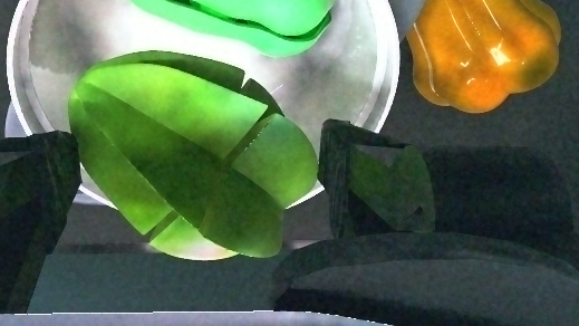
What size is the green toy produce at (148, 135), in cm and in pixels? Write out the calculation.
Actual size ~ 4.2 cm
Endpoints: (111, 201), (194, 55)
Size in the image = sqrt((194 - 111)**2 + (201 - 55)**2) = 168 px
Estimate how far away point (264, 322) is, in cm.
5.6
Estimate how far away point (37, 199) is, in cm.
15.2
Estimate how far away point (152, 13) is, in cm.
23.3
